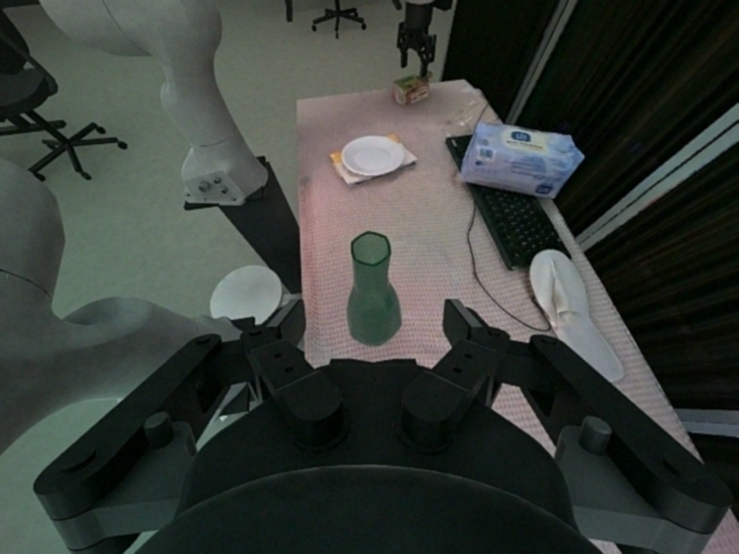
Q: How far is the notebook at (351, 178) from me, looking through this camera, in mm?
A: 644 mm
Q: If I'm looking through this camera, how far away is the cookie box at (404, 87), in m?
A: 0.780 m
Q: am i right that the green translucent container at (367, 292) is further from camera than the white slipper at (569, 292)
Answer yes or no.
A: no
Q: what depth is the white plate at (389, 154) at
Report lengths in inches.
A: 26.9 in
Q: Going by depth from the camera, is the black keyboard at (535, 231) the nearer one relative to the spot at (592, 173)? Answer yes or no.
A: yes
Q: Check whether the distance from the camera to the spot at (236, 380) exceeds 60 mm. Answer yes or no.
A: yes
